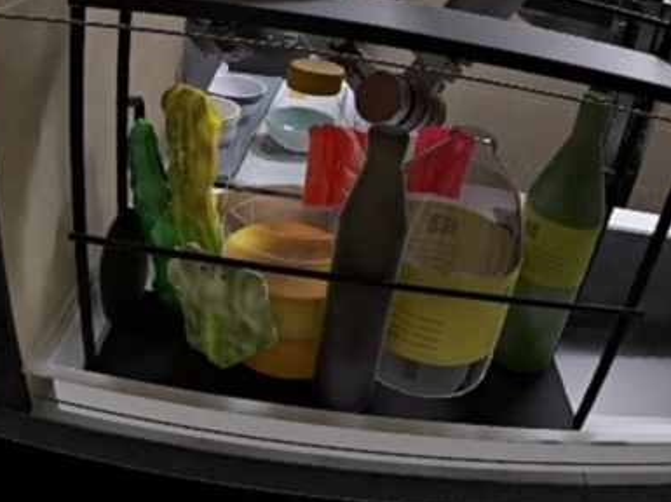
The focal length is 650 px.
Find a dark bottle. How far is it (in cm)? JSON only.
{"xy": [361, 229], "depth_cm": 43.2}
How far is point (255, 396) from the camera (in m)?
0.508
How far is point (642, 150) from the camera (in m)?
1.280
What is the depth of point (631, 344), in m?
1.067
